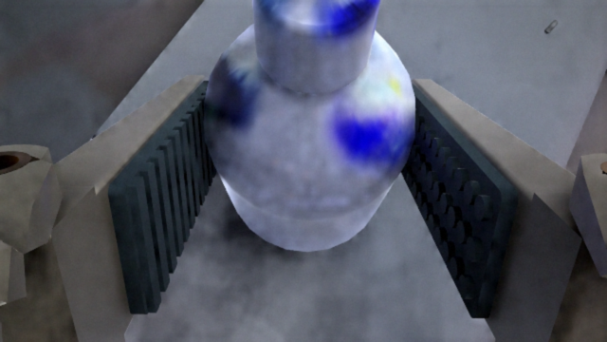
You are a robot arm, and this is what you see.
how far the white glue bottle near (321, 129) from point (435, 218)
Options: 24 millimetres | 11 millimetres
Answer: 24 millimetres
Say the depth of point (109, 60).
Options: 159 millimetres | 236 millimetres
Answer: 159 millimetres
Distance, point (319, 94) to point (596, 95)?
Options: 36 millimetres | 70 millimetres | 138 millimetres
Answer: 138 millimetres
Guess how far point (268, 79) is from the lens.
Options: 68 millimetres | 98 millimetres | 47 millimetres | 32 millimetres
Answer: 68 millimetres
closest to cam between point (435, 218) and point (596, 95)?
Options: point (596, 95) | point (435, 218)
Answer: point (435, 218)
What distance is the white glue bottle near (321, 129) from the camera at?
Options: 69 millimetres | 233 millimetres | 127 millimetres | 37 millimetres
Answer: 69 millimetres
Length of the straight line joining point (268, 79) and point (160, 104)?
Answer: 22 millimetres
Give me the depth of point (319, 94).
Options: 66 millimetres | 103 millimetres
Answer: 66 millimetres
